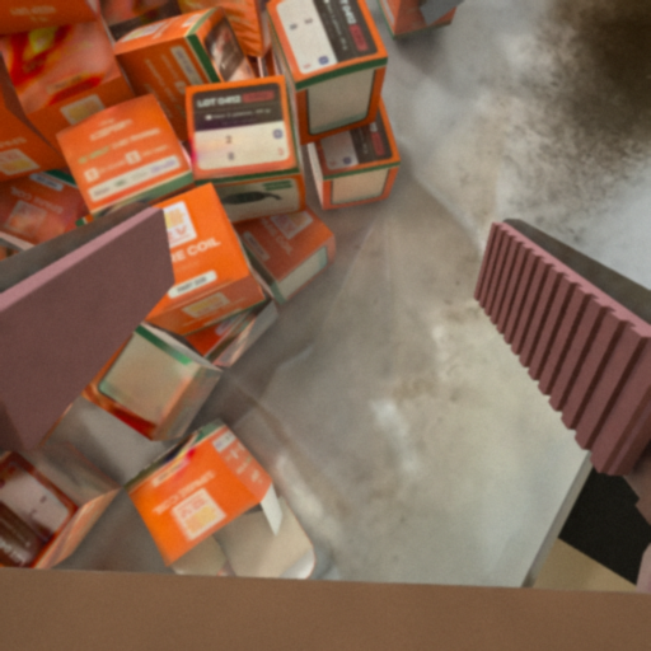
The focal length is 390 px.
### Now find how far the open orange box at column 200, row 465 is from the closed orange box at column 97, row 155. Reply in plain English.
I'd say 157 mm.

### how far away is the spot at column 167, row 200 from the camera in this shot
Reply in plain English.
Approximately 177 mm.

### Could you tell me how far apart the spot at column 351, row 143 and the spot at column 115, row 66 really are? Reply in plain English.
Looks like 126 mm.

